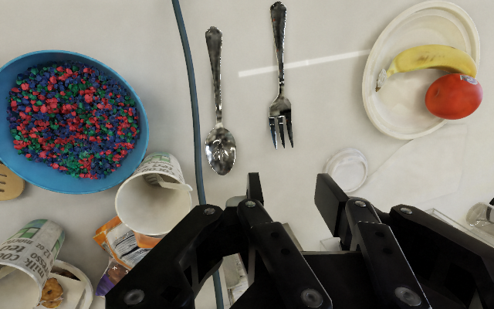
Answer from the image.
1. Alignment to the blue-grey cord at (203, 202), two components please: lateral and vertical. Tell me briefly.
Approximately 2.8 in to the left and 3.2 in down.
2. Alignment to the yellow banana, two components please: lateral and vertical. Tell me briefly.
Approximately 11.1 in to the right and 3.0 in up.
3. Alignment to the spot at pixel (60, 39), two components please: lateral and vertical. Tell me briefly.
Approximately 9.9 in to the left and 4.0 in up.
